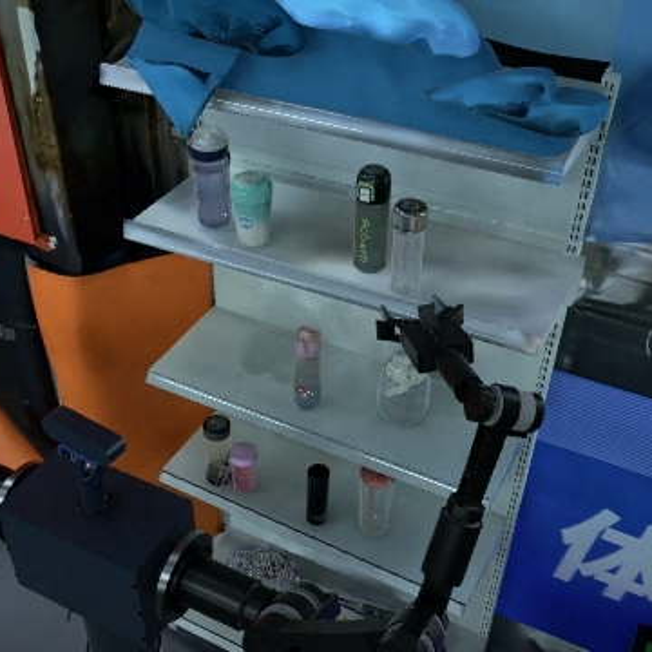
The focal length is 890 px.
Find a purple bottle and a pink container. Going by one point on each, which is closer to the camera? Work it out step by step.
Purple bottle: pixel (203, 151), depth ≈ 181.3 cm
Pink container: pixel (247, 459), depth ≈ 232.5 cm
Compare the depths: 181.3 < 232.5
Closer: purple bottle
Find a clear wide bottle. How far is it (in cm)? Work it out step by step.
Pixel: (406, 408)
Opposite edges: (382, 371), (423, 412)
Size in the image = √((423 − 382)² + (412 − 371)²) = 58 px
Physical size ≈ 13.5 cm
Depth = focal length × physical size ÷ size in the image = 890 × 13.5 ÷ 58 = 207.2 cm
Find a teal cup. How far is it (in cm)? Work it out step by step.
Pixel: (258, 205)
Opposite edges: (251, 170), (251, 245)
Size in the image = 245 − 170 = 75 px
Physical size ≈ 16.0 cm
Depth = focal length × physical size ÷ size in the image = 890 × 16.0 ÷ 75 = 189.9 cm
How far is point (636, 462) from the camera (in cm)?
212.5
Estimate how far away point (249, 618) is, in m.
1.50
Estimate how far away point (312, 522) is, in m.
2.31
